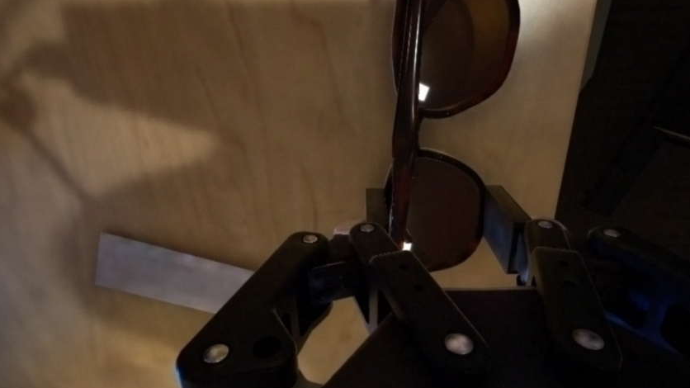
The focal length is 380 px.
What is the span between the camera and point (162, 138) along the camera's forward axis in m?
0.189

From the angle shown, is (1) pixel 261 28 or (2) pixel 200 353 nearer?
(2) pixel 200 353

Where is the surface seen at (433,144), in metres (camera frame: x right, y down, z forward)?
(0.044, -0.024, 0.184)

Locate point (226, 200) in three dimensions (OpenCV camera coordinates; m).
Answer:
(-0.061, 0.003, 0.200)

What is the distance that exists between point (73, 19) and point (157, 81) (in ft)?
0.131

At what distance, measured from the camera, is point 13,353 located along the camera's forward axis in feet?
0.804

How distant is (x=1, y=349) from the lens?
24.4 cm

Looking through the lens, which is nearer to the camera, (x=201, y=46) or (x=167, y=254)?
(x=201, y=46)

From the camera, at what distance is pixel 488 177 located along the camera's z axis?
19.0 centimetres

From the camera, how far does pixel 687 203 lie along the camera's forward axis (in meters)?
0.978

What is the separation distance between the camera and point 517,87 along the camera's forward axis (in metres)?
0.172

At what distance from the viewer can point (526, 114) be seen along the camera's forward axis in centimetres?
17.7

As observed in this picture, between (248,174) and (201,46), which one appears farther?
(248,174)

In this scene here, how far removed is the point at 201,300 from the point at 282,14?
159mm

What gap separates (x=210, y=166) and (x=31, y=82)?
0.280 feet

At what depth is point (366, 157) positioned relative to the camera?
0.618ft

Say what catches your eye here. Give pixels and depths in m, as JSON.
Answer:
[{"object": "flat pale rectangular strip", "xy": [149, 268], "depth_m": 0.215}, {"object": "sunglasses", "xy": [441, 78], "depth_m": 0.149}]

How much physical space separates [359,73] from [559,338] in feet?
0.445
